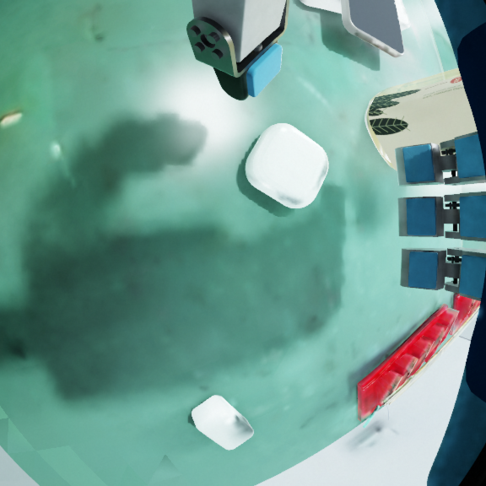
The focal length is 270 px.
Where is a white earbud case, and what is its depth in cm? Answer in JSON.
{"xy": [293, 156], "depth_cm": 16.6}
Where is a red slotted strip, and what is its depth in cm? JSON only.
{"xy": [371, 395], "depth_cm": 27.7}
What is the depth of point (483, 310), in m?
0.013
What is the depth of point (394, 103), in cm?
19.0
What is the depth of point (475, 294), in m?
0.118
